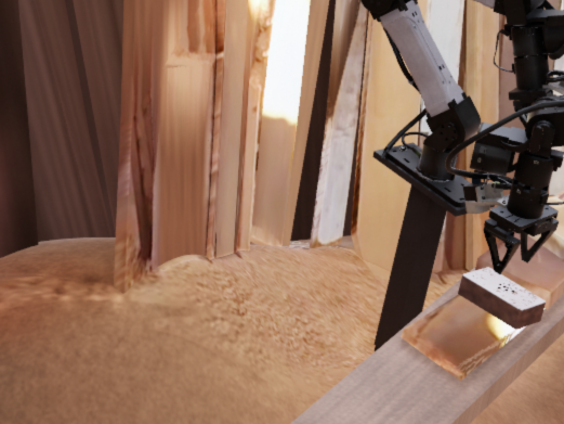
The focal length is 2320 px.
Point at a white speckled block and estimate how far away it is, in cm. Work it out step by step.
Position in the image: (508, 294)
Endpoints: (462, 274), (540, 320)
Apparent size = √((540 − 462)² + (320 − 274)²) = 91 px
True size ≈ 14.4 cm
Distance = focal length × true size ÷ apparent size = 2320 × 14.4 ÷ 91 = 367.1 cm
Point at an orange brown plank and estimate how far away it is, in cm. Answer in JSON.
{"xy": [457, 351], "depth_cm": 355.0}
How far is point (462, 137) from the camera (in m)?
3.970
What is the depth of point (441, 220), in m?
4.109
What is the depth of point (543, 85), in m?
3.876
